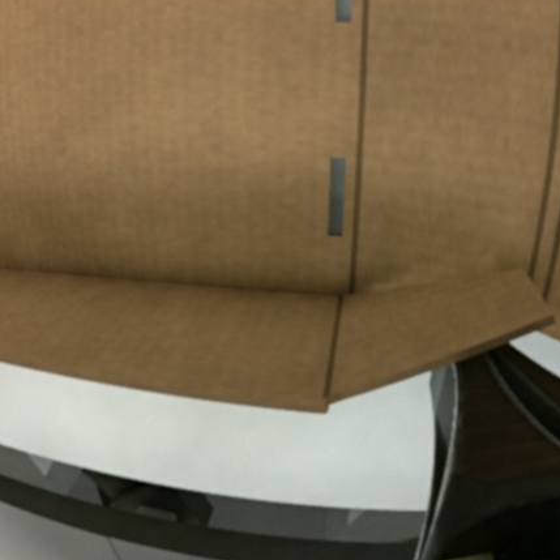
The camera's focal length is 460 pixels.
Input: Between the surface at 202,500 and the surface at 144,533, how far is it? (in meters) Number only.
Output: 0.117
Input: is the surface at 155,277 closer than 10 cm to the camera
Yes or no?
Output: no
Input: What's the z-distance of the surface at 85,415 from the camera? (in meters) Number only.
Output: 0.207
